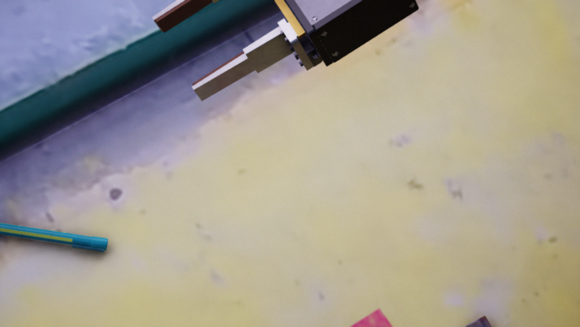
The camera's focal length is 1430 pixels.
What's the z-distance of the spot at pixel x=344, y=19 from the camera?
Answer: In camera coordinates, the spot at pixel x=344, y=19 has a depth of 105.4cm.
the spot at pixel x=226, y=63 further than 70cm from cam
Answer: Yes
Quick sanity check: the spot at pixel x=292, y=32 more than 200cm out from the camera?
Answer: No
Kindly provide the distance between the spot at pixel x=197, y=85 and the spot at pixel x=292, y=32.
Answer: The distance separating the spot at pixel x=197, y=85 and the spot at pixel x=292, y=32 is roughly 8.3cm.
